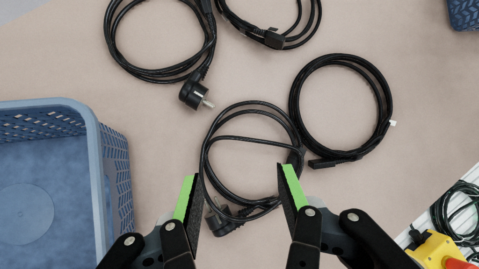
the black coiled cable located at column 223, row 217 left or right of hand = Left.
gap fingertips pixel column 371, row 116 = 30.8 centimeters.
fingertip plane to the black coiled cable located at column 223, row 217 = 7.4 centimeters.
tool tip to pixel column 231, row 88 = 20.7 centimeters.
